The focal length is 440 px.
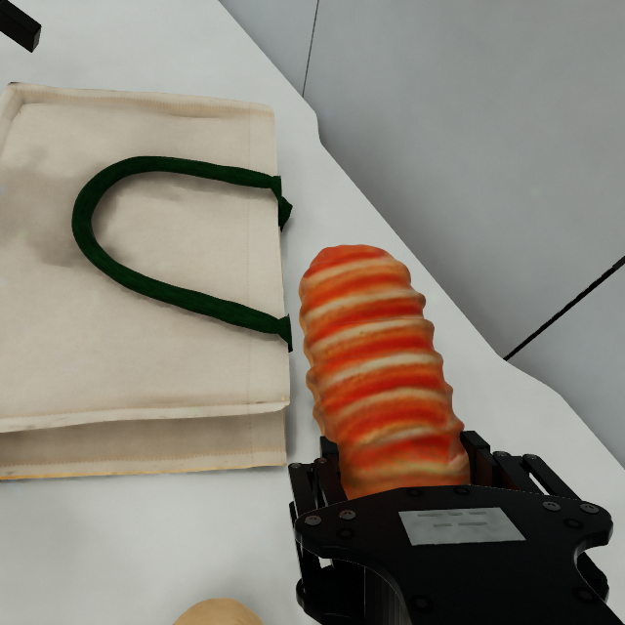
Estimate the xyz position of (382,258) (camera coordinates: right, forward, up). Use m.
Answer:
(0.037, 0.233, 0.029)

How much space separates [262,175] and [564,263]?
250 millimetres

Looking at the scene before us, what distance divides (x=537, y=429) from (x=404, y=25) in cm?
36.7

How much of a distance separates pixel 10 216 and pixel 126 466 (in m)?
0.205

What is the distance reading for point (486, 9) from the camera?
0.324 metres

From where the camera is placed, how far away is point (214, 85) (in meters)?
0.544

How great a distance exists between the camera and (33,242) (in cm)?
32.6

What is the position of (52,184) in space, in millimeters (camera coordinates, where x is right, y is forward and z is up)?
(-207, 351, 102)

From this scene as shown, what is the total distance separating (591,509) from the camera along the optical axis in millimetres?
128

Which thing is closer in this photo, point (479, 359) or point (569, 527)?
point (569, 527)

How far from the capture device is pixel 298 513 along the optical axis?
13.4 cm

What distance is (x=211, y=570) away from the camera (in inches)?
10.74

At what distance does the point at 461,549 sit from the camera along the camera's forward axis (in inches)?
4.41

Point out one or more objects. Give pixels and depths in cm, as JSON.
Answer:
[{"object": "cream handbag", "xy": [89, 247], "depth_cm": 31.4}]

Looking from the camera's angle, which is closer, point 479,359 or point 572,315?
point 572,315

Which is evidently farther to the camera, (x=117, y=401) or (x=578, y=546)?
(x=117, y=401)

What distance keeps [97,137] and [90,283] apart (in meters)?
0.144

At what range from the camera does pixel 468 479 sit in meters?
0.184
